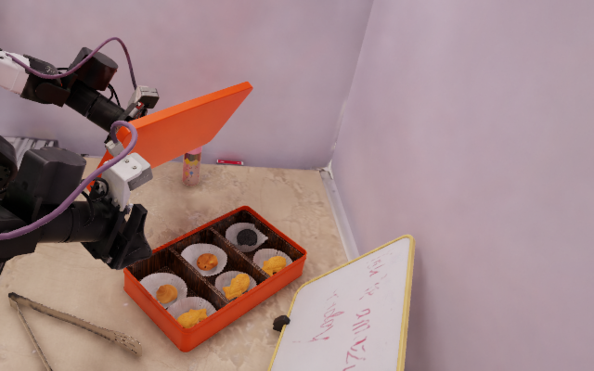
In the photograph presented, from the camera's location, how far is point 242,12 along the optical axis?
118.3 cm

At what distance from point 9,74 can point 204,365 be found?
2.016 ft

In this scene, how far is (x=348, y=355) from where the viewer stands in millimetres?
741

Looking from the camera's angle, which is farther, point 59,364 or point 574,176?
point 59,364

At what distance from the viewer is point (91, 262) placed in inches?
39.99

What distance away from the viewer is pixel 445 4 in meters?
0.857

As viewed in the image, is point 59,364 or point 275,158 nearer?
point 59,364

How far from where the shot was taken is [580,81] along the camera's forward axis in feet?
1.796

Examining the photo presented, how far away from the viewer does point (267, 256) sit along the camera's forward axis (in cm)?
109.4

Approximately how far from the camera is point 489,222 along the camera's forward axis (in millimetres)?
696

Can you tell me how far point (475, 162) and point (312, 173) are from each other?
708 mm

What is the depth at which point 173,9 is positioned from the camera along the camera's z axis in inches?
45.69

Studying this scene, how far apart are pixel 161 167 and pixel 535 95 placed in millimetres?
947

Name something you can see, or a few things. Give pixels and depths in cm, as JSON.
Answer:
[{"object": "pink bottle", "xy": [189, 175], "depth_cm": 124.9}, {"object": "white paper cup", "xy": [261, 236], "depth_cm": 113.6}, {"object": "orange box lid", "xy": [173, 125], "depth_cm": 87.4}]

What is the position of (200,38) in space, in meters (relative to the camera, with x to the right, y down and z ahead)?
(-0.232, -0.351, 1.207)

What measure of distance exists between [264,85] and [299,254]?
0.471 meters

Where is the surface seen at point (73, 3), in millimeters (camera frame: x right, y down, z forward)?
(-498, -407, 1127)

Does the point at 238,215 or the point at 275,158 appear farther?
the point at 275,158
